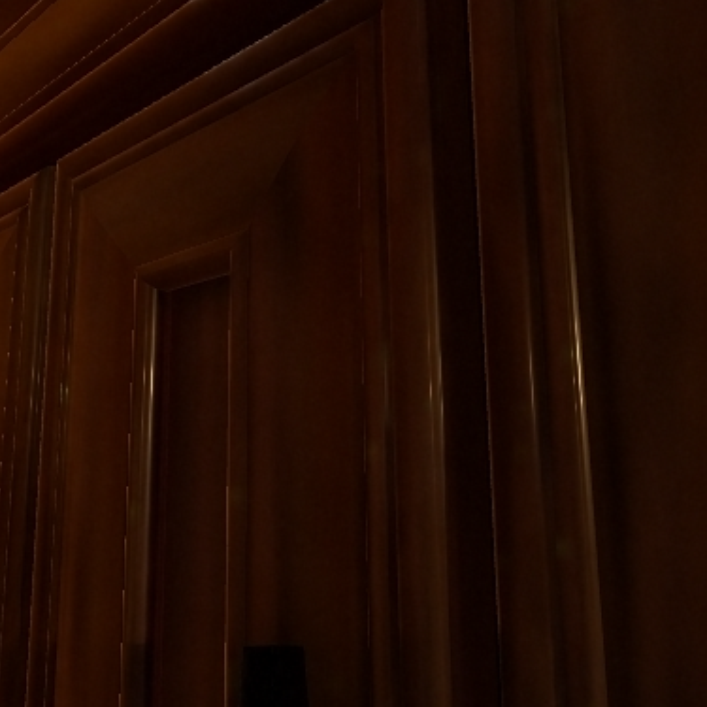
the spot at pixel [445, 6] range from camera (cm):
16.5
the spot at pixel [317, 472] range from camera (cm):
15.6
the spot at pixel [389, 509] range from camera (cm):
14.6
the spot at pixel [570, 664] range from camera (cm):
12.1
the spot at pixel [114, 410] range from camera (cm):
20.7
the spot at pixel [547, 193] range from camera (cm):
13.3
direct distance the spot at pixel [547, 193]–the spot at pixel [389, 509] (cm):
6.8
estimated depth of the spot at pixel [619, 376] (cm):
12.2
